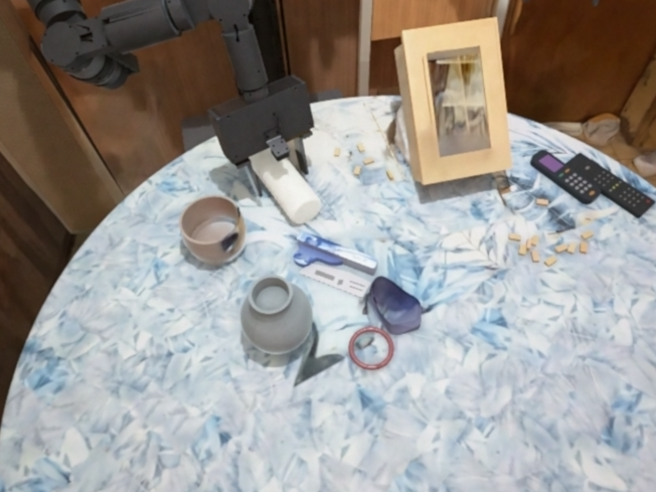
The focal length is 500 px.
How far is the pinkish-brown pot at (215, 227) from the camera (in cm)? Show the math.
Real size ~ 11.6 cm
Edges: (197, 198), (229, 261)
Apparent size = sqrt((229 - 197)**2 + (261 - 198)**2) = 71 px
Depth = focal length * real size / apparent size = 500 * 11.6 / 71 = 81.7 cm
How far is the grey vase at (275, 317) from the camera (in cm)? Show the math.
Real size ~ 10.2 cm
Edges: (259, 348), (294, 283)
Apparent size = sqrt((294 - 259)**2 + (348 - 283)**2) = 74 px
Depth = focal length * real size / apparent size = 500 * 10.2 / 74 = 68.9 cm
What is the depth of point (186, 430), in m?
0.695
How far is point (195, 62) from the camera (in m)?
1.578
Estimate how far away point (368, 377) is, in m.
0.732
